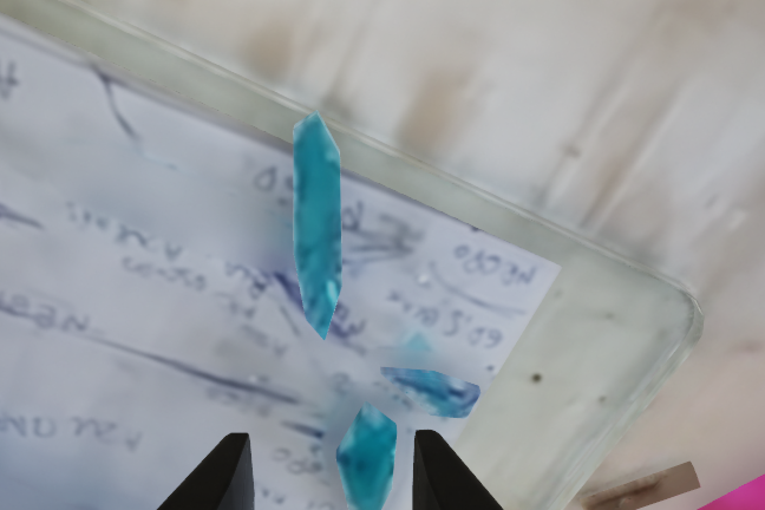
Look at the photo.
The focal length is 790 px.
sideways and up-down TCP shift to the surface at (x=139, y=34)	1.4 inches to the left / 1.9 inches up
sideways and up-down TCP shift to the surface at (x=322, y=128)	0.1 inches to the left / 1.2 inches up
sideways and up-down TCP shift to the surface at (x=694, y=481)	3.5 inches to the right / 2.5 inches down
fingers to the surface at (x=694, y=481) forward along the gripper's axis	2.4 inches
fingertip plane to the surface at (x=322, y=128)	2.2 inches
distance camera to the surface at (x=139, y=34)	5.7 inches
